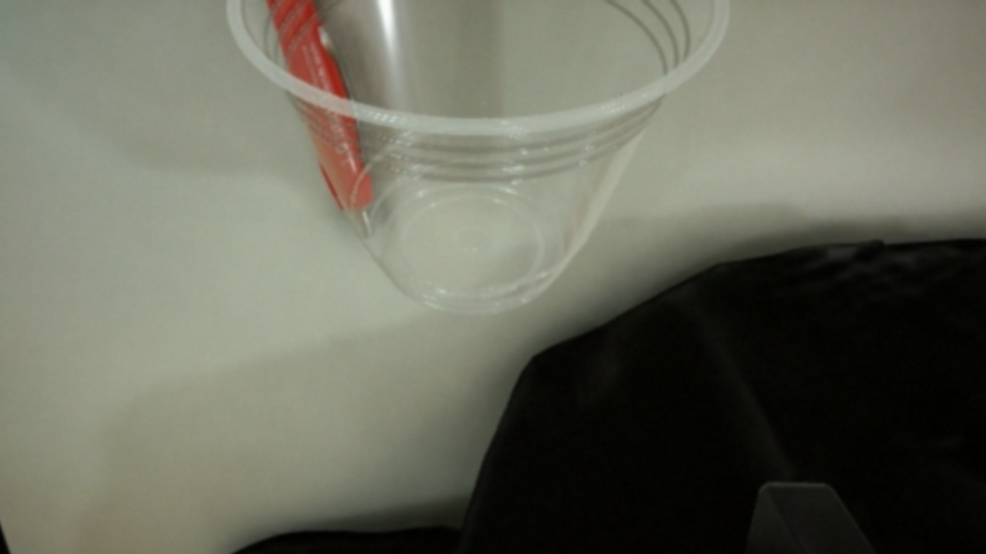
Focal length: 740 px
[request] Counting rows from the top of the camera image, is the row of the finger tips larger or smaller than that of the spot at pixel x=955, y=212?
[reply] The row number is larger for the finger tips.
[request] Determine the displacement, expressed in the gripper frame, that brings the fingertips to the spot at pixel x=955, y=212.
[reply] The hand-frame displacement from the fingertips to the spot at pixel x=955, y=212 is 0.159 m to the right, 0.011 m down and 0.131 m forward.
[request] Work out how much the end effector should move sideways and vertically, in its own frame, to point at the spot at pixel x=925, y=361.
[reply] The alignment correction needed for the spot at pixel x=925, y=361 in the tool frame is 0.159 m to the right and 0.058 m down.
